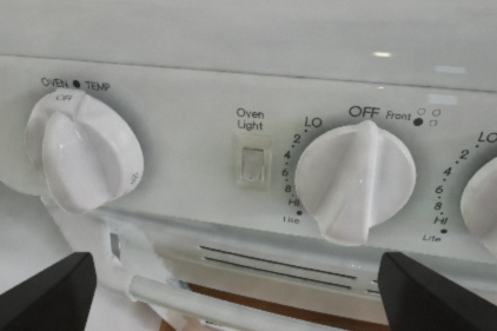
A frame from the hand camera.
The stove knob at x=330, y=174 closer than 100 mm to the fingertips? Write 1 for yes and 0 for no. 1
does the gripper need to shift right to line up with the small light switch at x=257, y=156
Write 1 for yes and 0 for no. 1
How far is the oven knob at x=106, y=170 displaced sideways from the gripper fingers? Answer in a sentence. With respect to the gripper tips, the lateral displacement of the oven knob at x=106, y=170 is 6.2 cm left.
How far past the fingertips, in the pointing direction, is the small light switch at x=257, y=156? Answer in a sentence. The small light switch at x=257, y=156 lies ahead of the gripper tips, along the gripper axis, by 9.2 cm.
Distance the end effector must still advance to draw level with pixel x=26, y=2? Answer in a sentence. The forward distance from the fingertips along the gripper's axis to pixel x=26, y=2 is 10.7 cm.
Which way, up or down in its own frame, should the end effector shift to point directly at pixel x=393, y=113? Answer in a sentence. For pointing at pixel x=393, y=113, the required vertical shift in the gripper frame is up.
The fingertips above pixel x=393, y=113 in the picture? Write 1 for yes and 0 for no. 0.
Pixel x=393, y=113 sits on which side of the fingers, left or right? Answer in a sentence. From the hand's current position, pixel x=393, y=113 is to the right.
